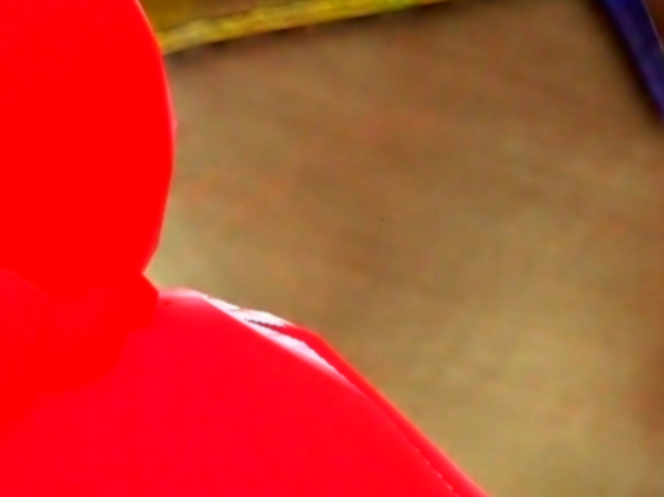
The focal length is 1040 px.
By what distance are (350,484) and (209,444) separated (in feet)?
0.034

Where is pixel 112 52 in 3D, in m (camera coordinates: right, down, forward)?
(-0.015, -0.014, 0.071)

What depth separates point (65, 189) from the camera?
70 mm

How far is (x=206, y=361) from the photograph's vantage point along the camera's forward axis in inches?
2.89

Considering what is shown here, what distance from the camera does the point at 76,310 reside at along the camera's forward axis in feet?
0.232

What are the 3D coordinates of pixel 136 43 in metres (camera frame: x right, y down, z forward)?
(-0.014, -0.015, 0.074)

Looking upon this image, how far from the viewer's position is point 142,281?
77 mm

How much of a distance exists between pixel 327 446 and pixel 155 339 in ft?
0.047

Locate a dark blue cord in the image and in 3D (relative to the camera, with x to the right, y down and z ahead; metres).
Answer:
[643, 56], at (0.072, -0.044, 0.245)

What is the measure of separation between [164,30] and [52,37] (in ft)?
0.540

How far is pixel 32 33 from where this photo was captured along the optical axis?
0.222 ft

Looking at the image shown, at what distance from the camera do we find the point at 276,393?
0.242 feet

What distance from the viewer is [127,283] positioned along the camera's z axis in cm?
7.5

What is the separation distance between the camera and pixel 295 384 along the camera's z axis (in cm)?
7.5
